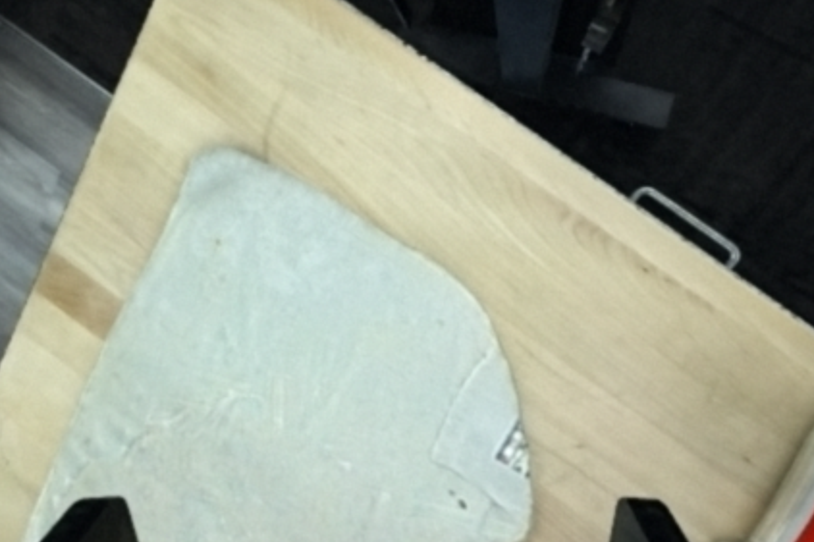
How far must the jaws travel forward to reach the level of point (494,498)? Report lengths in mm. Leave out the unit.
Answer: 198
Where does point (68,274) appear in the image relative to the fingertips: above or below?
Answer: above
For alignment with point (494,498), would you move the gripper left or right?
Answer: right
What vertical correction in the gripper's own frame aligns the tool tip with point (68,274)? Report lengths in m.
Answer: down 0.057
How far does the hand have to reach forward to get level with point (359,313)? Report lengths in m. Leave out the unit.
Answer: 0.243
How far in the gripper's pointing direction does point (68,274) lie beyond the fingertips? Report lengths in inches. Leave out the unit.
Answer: 11.8
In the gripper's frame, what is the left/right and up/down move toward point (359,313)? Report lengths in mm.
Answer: left 34, then down 67
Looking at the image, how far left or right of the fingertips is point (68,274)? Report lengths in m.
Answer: left 0.278
